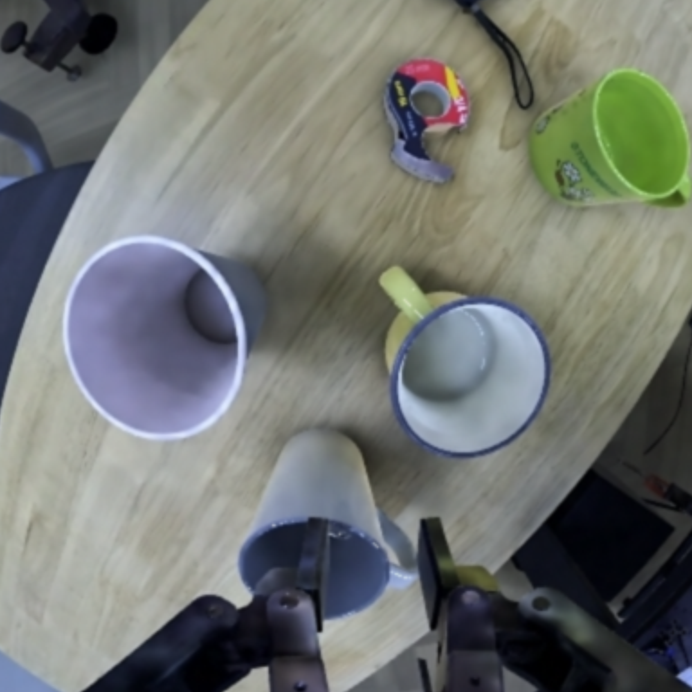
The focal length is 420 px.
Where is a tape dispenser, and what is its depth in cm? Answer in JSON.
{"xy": [426, 69], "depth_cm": 25.5}
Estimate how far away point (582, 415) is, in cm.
32.5
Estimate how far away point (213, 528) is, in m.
0.330
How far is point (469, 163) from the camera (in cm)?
28.6
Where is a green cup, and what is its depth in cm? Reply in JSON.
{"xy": [638, 127], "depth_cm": 23.6}
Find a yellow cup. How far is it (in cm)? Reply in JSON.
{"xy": [492, 361], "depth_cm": 29.6}
